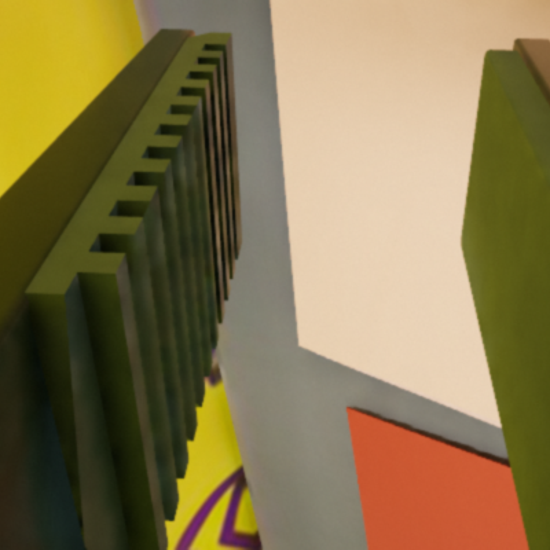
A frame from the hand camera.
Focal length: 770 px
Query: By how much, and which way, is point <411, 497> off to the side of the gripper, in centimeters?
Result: That's 2.1 cm right.
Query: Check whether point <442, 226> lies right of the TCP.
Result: Yes.
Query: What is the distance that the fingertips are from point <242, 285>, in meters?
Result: 0.168 m.
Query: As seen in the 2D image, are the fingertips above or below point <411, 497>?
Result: In the 2D image, the fingertips are above point <411, 497>.
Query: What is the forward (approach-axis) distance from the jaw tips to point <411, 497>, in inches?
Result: 3.5 in more.
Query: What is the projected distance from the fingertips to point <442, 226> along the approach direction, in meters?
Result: Something like 0.085 m.
